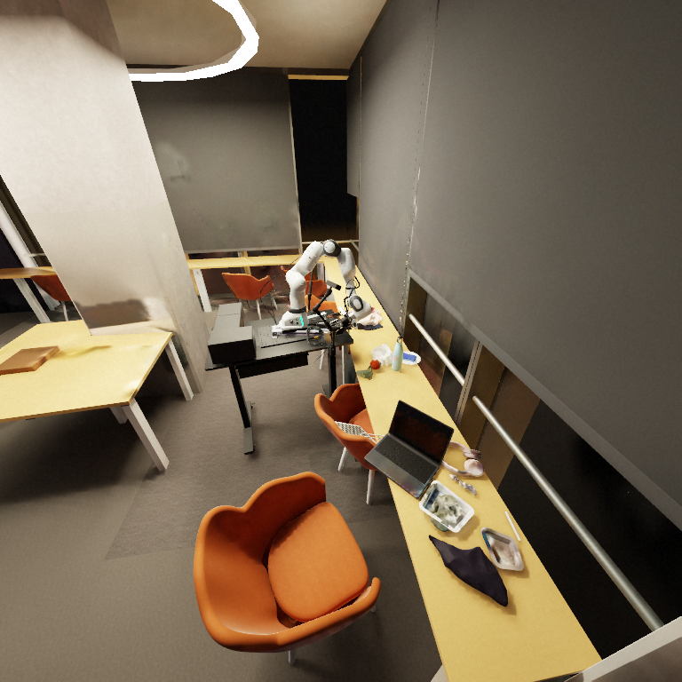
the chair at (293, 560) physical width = 0.7 m.
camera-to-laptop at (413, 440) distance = 1.4 m.
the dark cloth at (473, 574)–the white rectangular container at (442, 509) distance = 0.2 m.
